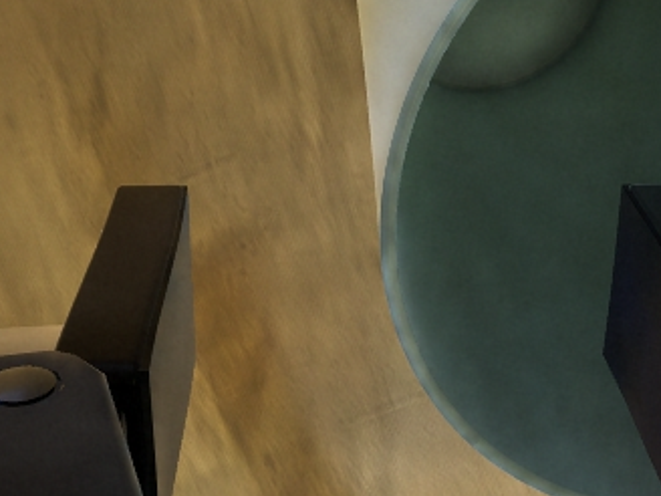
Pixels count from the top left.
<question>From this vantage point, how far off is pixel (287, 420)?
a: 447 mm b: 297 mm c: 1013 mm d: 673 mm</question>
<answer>b: 297 mm</answer>
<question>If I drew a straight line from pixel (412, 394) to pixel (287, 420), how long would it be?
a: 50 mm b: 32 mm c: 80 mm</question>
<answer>b: 32 mm</answer>
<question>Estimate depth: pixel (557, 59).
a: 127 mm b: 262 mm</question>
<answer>b: 262 mm</answer>
